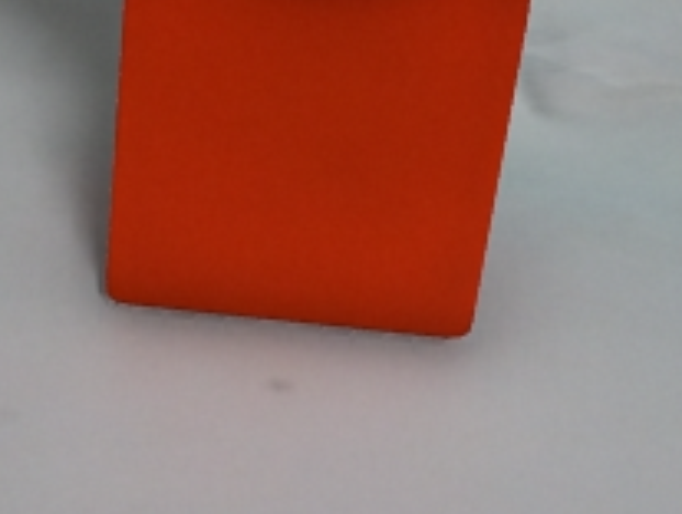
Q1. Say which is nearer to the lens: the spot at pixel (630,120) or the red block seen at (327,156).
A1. The red block seen at (327,156).

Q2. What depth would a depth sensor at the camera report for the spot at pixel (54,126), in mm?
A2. Approx. 290 millimeters.

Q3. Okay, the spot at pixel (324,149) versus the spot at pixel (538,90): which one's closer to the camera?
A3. The spot at pixel (324,149).

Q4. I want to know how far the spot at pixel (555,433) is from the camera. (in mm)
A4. Approx. 226 millimeters.

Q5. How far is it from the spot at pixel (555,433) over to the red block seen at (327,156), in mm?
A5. Approx. 45 millimeters.

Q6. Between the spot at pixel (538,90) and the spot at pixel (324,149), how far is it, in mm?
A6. Approx. 110 millimeters.

